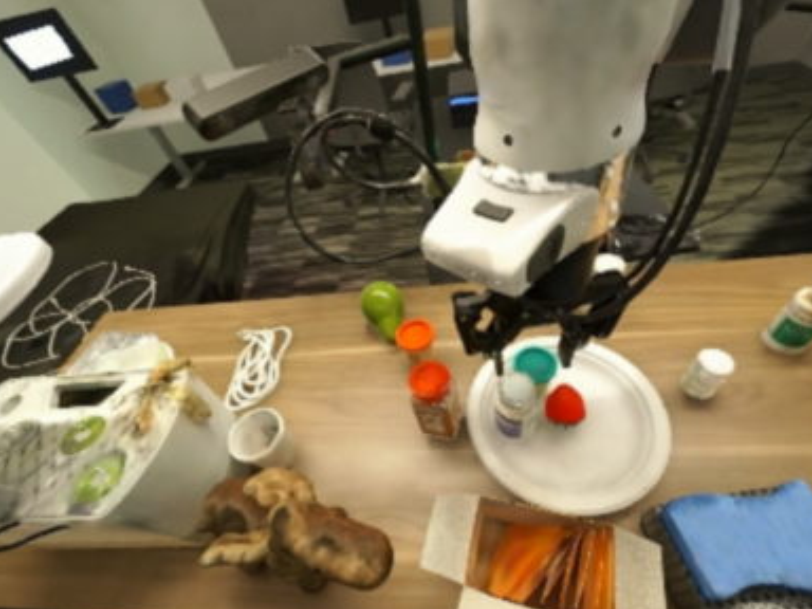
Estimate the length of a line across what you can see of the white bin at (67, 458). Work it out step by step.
Real span ≈ 18.3 cm
Opposite edges: (63, 374), (72, 547)
Span in the image = √((72 - 63)² + (547 - 374)²) = 173 px
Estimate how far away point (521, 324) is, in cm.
29.7
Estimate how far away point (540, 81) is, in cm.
15.1
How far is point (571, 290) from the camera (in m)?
0.247
